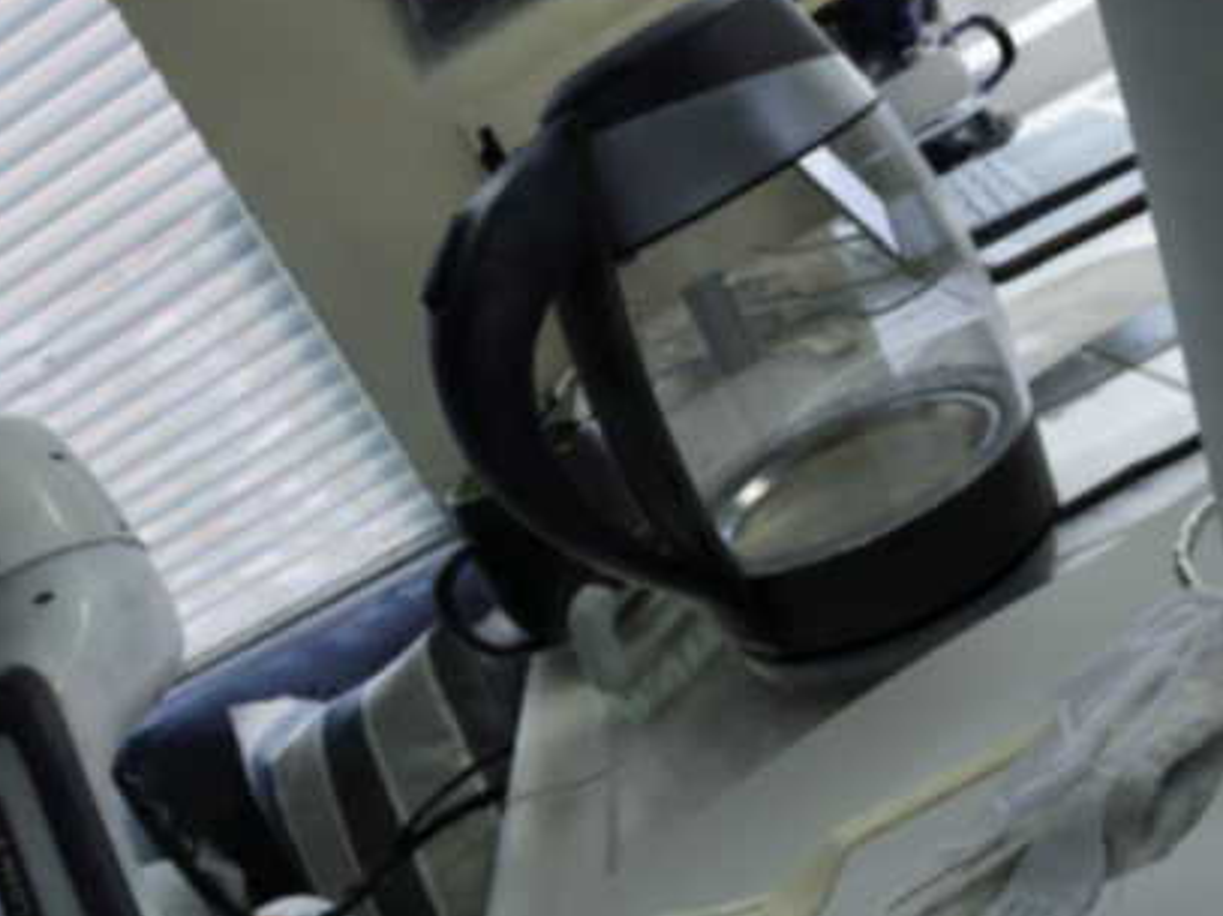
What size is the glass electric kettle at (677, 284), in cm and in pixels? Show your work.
True size ≈ 23.0 cm
Opposite edges: (550, 93), (912, 636)
Size in the image = √((912 - 550)² + (636 - 93)²) = 653 px
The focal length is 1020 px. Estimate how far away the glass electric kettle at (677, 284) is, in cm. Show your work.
Distance from the camera = focal length · true size / size in the image = 1020 · 23.0 / 653 = 35.9 cm
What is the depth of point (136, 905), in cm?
46.1
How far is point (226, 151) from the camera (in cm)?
142.5
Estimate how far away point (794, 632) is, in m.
0.390
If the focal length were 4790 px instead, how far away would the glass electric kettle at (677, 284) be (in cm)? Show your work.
Distance from the camera = focal length · true size / size in the image = 4790 · 23.0 / 653 = 168.7 cm
